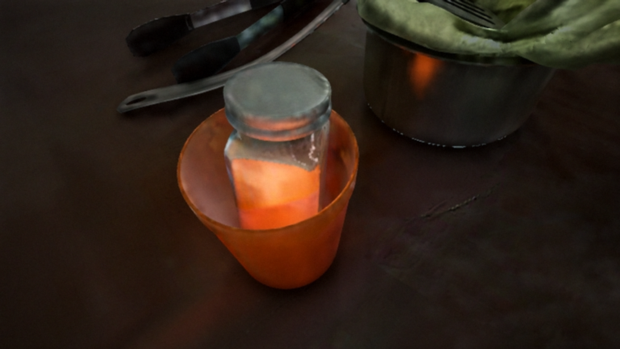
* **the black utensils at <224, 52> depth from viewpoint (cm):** 30.8
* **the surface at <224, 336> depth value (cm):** 17.2
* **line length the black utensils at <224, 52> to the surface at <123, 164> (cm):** 13.8
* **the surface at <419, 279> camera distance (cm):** 18.5
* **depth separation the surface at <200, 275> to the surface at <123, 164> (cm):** 5.9
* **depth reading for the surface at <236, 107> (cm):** 11.6
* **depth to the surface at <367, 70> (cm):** 25.0
